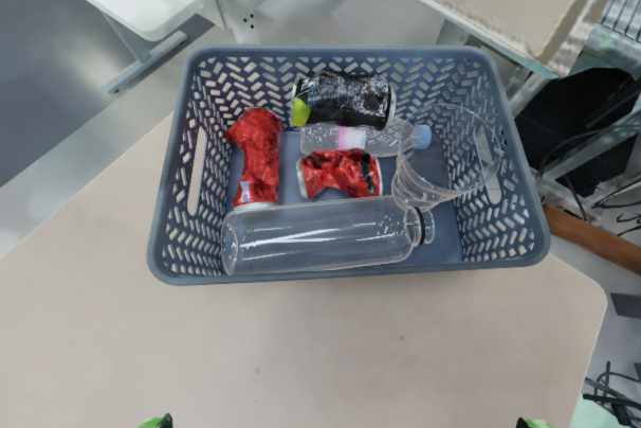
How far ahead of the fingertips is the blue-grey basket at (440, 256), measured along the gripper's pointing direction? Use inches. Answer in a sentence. Along where the gripper points, the separation between its tips and the blue-grey basket at (440, 256) is 9.9 inches.
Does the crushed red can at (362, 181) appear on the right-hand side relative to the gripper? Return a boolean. True
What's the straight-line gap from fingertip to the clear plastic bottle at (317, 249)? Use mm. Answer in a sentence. The distance separating the clear plastic bottle at (317, 249) from the fingertips is 182 millimetres.
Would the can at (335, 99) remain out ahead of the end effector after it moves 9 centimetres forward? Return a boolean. True
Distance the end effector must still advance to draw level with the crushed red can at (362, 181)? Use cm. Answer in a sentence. The fingertips would draw level with the crushed red can at (362, 181) after a forward move of 22.6 centimetres.
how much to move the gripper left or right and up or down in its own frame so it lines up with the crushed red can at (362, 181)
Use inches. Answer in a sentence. The alignment correction needed for the crushed red can at (362, 181) in the tool frame is 1.0 inches to the right and 4.4 inches up.
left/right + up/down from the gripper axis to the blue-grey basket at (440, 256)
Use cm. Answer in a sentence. In the tool frame, pointing the fingers straight at the blue-grey basket at (440, 256) calls for a shift of 12.2 centimetres to the right and 2.4 centimetres up.
